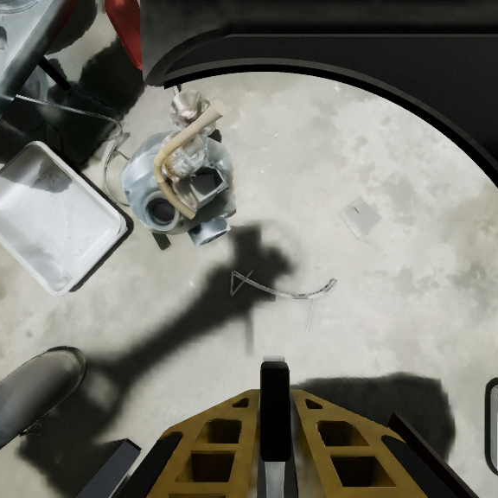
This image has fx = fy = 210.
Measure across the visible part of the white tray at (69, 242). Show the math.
Actual size ≈ 22.1 cm
Opposite edges: (10, 253), (84, 180)
Size in pixels = √((84 - 10)² + (253 - 180)²) = 104 px
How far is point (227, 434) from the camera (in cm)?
6.5
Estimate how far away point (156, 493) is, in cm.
4.1
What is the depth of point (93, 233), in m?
0.505
